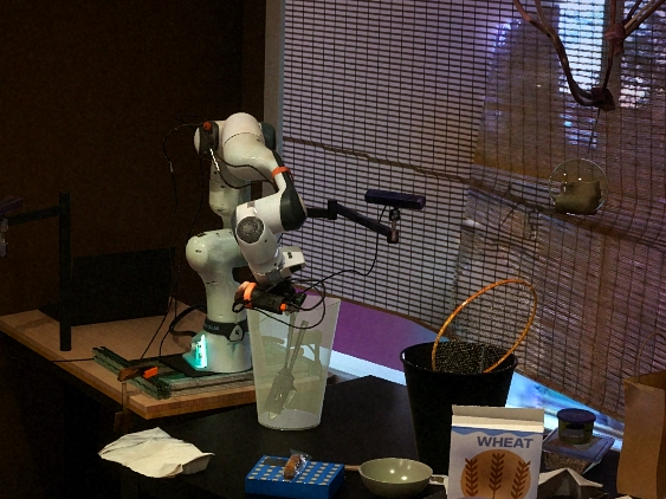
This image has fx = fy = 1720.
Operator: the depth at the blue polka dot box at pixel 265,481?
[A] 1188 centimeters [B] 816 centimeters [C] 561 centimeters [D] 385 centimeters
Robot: D
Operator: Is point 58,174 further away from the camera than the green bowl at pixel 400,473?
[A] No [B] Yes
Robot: B
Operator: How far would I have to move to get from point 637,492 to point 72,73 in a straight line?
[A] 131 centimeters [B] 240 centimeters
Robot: B
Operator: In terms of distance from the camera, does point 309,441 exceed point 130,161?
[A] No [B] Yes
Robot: A
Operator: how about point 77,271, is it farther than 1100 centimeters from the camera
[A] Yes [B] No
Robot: B
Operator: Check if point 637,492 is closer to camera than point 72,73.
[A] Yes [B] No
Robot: A
